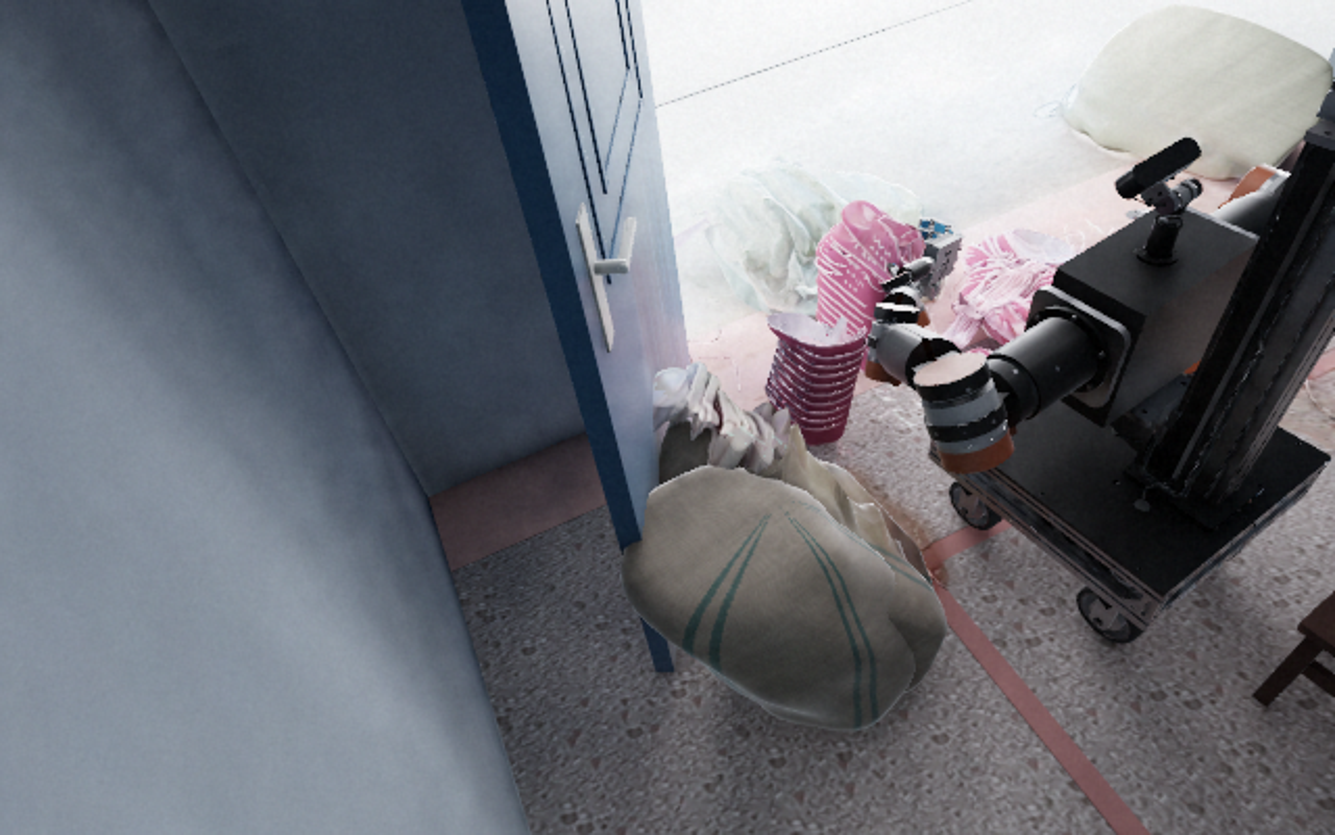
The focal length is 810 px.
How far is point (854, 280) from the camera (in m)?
2.250
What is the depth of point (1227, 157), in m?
2.757
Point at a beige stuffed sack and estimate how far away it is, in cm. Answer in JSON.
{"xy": [812, 652], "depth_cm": 140.4}
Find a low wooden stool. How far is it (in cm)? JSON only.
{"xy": [1306, 654], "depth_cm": 150.3}
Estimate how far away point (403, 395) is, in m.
2.066
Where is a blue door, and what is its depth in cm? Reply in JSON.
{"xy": [587, 191], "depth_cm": 112.9}
